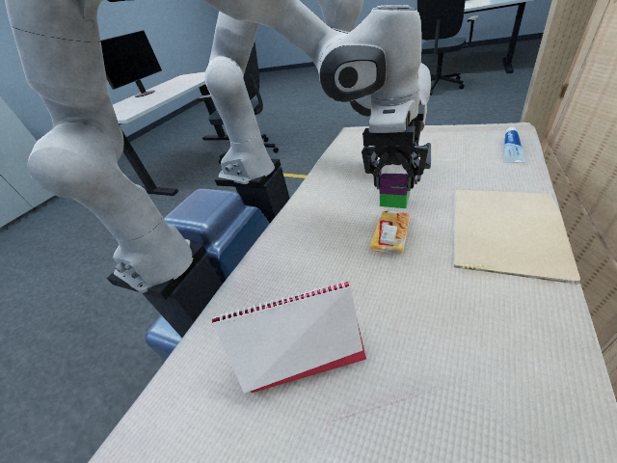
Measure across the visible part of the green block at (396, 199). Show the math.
Actual size: about 6.6 cm
Edges: (379, 199), (408, 199)
Apparent size = 408 - 379 = 29 px
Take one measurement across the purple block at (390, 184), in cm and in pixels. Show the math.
Actual size: about 6.2 cm
Edges: (379, 184), (407, 184)
Apparent size = 407 - 379 = 28 px
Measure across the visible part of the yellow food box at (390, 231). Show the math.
Actual size: about 7.3 cm
Edges: (376, 229), (405, 235)
Apparent size = sqrt((405 - 376)^2 + (235 - 229)^2) = 30 px
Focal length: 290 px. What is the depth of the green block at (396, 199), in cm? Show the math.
Depth = focal length * actual size / apparent size = 290 * 6.6 / 29 = 66.0 cm
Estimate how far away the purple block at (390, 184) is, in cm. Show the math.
Depth = focal length * actual size / apparent size = 290 * 6.2 / 28 = 64.2 cm
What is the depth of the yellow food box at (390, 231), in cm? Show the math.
Depth = focal length * actual size / apparent size = 290 * 7.3 / 30 = 70.6 cm
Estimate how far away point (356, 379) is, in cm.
48.7
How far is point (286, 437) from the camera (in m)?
0.441
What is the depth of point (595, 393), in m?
0.412
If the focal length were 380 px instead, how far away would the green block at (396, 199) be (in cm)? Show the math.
Depth = focal length * actual size / apparent size = 380 * 6.6 / 29 = 86.5 cm
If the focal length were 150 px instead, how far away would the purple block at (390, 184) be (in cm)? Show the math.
Depth = focal length * actual size / apparent size = 150 * 6.2 / 28 = 33.2 cm
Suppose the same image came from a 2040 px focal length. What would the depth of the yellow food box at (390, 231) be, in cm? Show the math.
Depth = focal length * actual size / apparent size = 2040 * 7.3 / 30 = 496.4 cm
